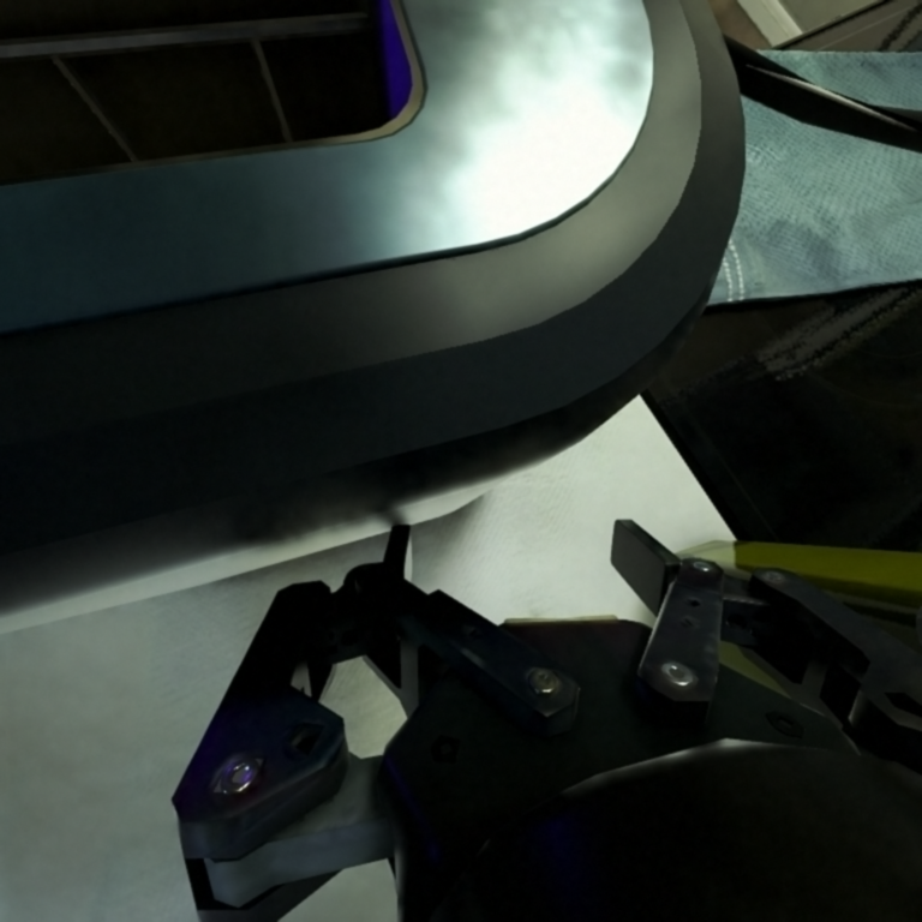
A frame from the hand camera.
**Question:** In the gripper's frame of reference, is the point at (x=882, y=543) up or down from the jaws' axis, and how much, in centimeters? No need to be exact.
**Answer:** 4 centimeters down.

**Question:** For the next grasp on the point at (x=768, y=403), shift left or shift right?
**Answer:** Right.

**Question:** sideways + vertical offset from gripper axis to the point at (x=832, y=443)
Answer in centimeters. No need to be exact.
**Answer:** 25 centimeters to the right, 2 centimeters up.

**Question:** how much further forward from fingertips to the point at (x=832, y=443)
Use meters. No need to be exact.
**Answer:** 0.09 meters.

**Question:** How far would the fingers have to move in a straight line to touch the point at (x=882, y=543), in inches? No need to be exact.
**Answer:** 11 inches.

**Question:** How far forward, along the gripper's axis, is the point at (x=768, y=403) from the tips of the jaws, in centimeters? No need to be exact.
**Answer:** 9 centimeters.

